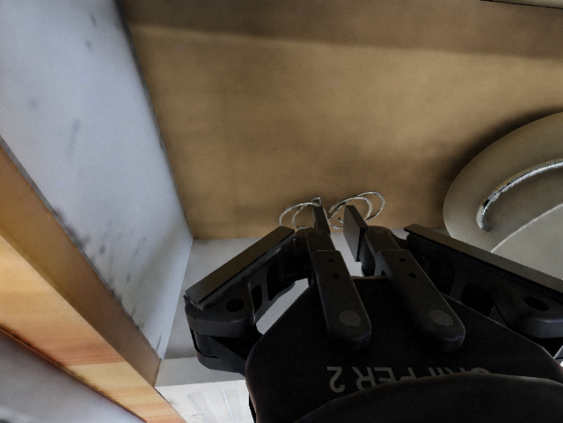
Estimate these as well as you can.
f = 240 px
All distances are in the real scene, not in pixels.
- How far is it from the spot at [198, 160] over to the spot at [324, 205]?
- 9.2 cm
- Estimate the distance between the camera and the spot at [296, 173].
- 15.1 cm
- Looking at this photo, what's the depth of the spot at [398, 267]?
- 8.7 cm
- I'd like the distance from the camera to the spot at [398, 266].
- 8.8 cm
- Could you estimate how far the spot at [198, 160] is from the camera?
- 13.5 cm
